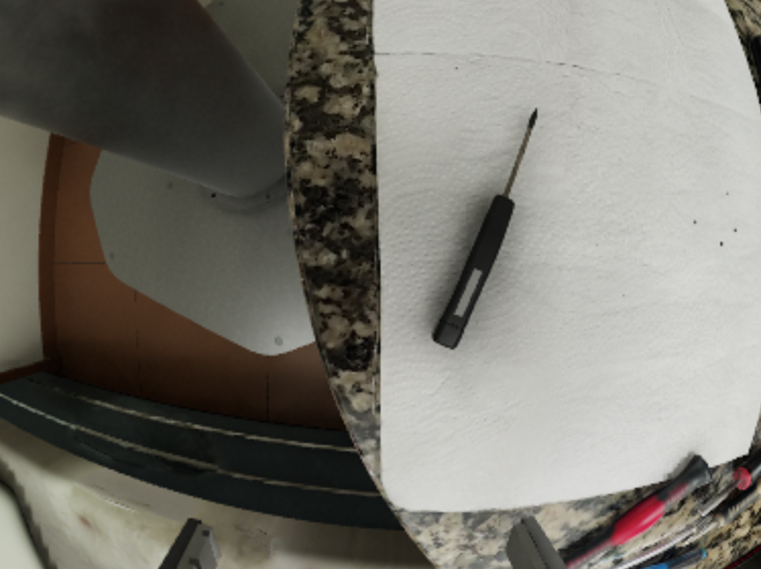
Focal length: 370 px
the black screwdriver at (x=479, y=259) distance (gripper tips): 9.6 cm.
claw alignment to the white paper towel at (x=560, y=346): 7.8 cm to the right, then 3.4 cm up.
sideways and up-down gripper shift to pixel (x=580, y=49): 9.6 cm to the right, then 16.1 cm up.
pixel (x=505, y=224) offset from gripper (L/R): 5.0 cm to the right.
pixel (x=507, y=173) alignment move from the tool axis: 5.5 cm to the right, then 9.9 cm up.
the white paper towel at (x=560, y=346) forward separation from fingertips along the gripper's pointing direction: 5.7 cm.
